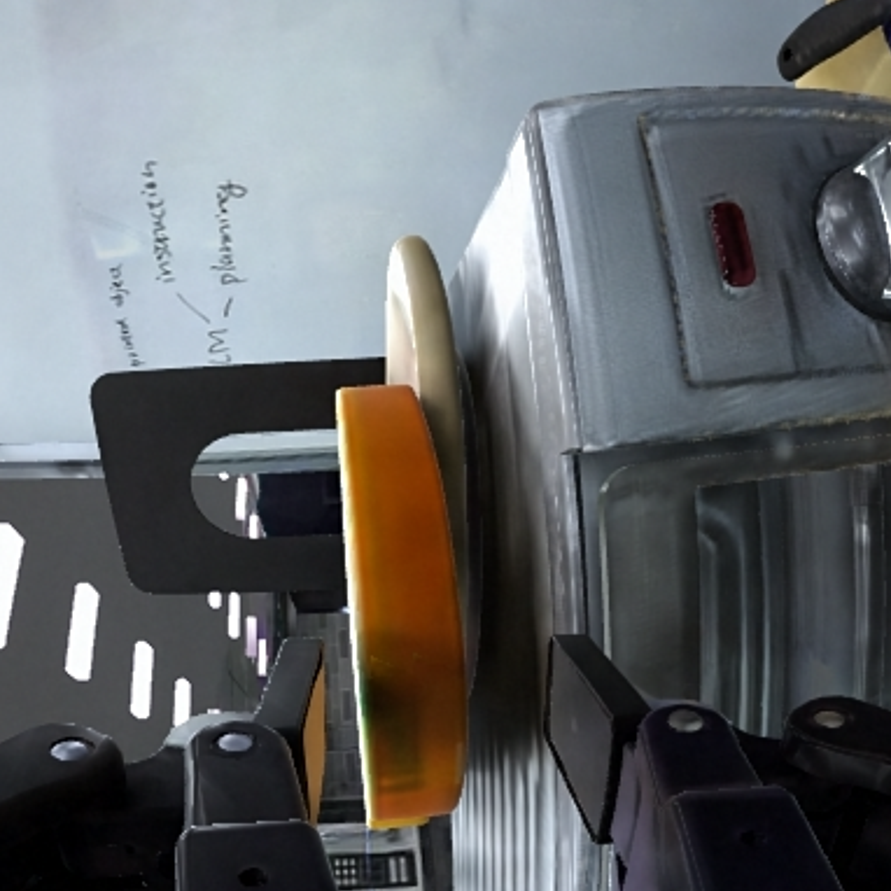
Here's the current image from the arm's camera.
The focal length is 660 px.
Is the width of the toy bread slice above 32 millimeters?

No.

